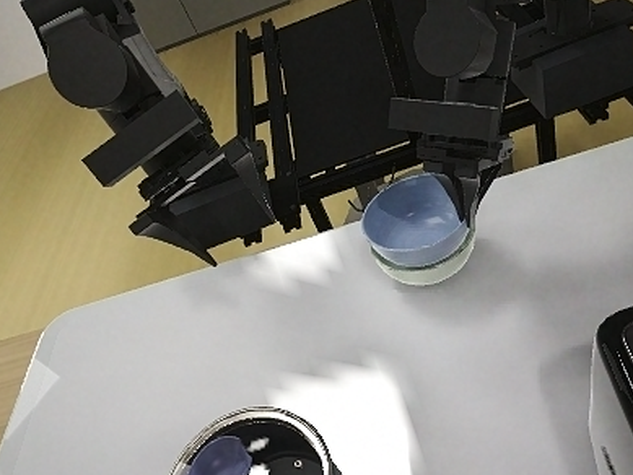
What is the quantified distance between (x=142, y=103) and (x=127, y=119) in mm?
19

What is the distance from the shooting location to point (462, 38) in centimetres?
48.7

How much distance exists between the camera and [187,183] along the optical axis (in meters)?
0.572

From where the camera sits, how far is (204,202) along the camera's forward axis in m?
0.923

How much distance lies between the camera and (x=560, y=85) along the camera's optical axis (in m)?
0.882

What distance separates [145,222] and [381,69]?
0.873m

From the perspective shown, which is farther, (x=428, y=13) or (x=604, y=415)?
(x=428, y=13)

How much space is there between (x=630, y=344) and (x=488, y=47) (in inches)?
10.51

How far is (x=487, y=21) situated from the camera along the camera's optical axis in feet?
1.660

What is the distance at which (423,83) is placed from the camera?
3.866 feet

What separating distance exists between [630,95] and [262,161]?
58.8cm

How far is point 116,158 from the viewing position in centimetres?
47.0

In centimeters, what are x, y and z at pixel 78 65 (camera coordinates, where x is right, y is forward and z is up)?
(-17.5, 46.6, 12.5)

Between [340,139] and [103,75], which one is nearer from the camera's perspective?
[103,75]

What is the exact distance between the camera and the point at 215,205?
924 millimetres

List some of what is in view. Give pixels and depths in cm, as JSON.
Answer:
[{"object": "blue bowl", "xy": [430, 222], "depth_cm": 73.8}]

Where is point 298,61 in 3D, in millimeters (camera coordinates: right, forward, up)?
(-39, 1439, 408)

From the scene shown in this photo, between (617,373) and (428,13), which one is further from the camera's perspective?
(428,13)
